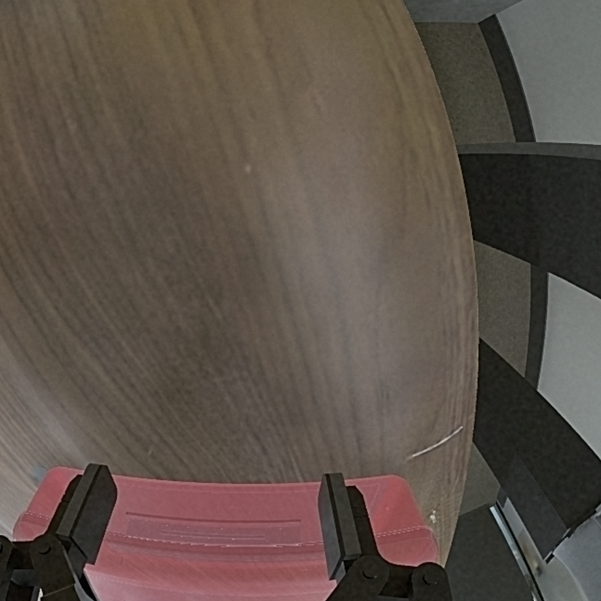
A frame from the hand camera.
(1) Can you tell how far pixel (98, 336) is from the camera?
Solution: 4.4 inches
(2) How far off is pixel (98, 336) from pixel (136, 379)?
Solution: 0.9 inches
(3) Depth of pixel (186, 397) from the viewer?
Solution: 5.0 inches
